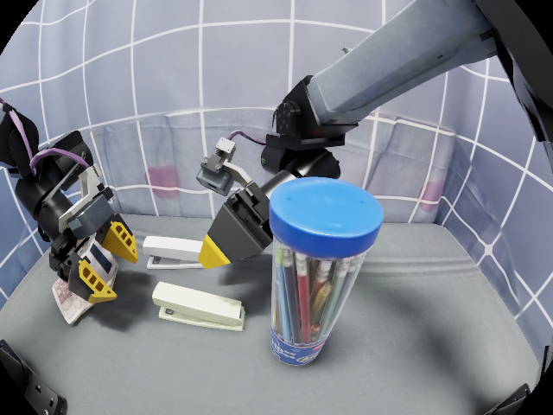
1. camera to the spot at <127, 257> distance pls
Estimated at 9.8 inches.
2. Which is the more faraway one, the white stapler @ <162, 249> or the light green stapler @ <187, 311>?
Probably the white stapler.
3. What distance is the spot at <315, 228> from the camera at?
Estimated at 3.9 inches.
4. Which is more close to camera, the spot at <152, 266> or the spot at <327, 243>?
That would be the spot at <327, 243>.
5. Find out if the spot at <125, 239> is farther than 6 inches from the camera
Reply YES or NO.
YES
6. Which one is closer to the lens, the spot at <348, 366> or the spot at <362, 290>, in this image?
The spot at <348, 366> is nearer.
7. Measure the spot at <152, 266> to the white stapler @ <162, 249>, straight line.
About 1.9 inches.
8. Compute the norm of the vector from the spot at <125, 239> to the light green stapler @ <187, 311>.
I get 5.0 inches.
